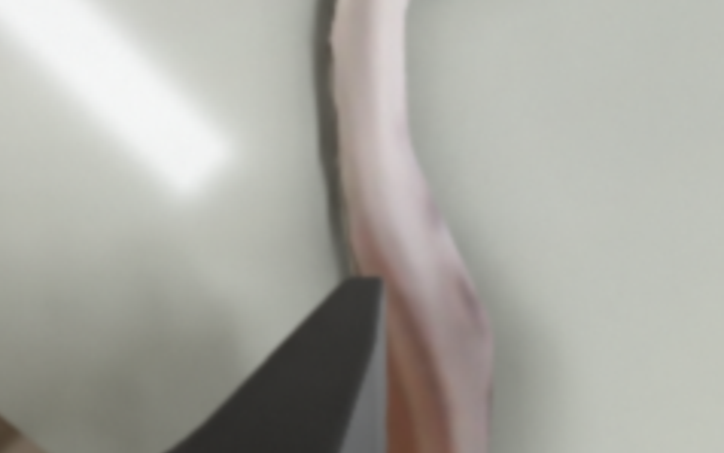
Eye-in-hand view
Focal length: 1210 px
I want to know how far the spot at pixel x=354, y=31 is from the camera. In centimeters, please. Leave out the unit. 11.8
From this vantage point, how far off is the spot at pixel x=406, y=244 (centimeters)? Leave out the unit. 12.2
Which has more distance from the camera: the spot at pixel x=339, y=329 or the spot at pixel x=418, y=232? spot at pixel x=418, y=232
I need the depth offset of the spot at pixel x=333, y=92 relative to the spot at pixel x=320, y=399, please. In centimeters, please. Leave out the unit. 5.7
What depth does the camera see the spot at pixel x=348, y=13 at (centimeters)? Leave out the unit. 11.7
Give me the direct distance from the spot at pixel x=339, y=329 to the spot at pixel x=354, y=31. In centimeters, please. Leave out the unit. 5.0
